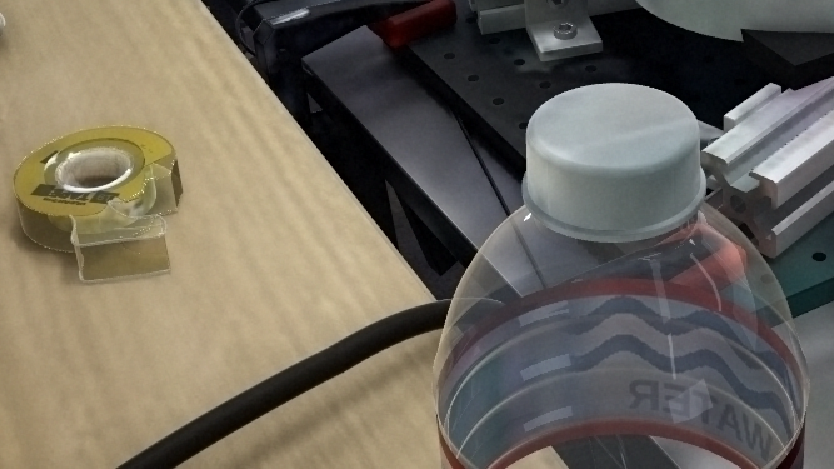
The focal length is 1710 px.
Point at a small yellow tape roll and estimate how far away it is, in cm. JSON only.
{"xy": [134, 164], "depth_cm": 58.8}
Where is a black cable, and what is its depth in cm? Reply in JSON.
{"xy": [375, 340], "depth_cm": 48.9}
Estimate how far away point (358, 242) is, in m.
0.569
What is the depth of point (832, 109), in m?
0.726
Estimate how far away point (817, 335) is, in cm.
66.8
